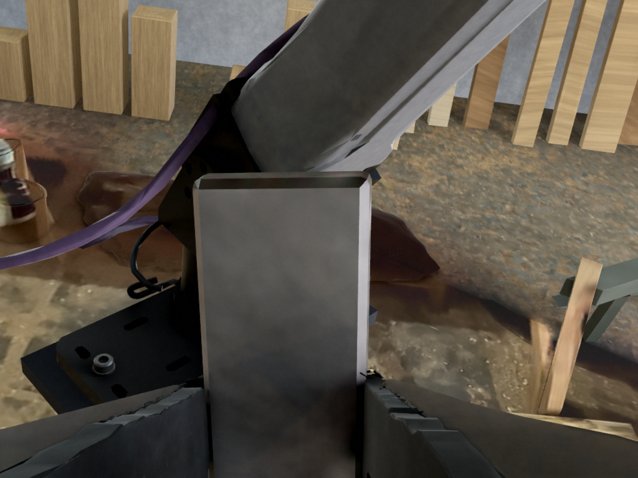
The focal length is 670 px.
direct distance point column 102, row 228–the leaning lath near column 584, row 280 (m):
1.534
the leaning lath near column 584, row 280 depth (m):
1.620
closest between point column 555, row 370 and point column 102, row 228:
point column 102, row 228
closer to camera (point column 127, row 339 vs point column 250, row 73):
point column 250, row 73
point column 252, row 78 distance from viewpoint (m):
0.286
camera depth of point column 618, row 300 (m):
1.803
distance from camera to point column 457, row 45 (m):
0.222
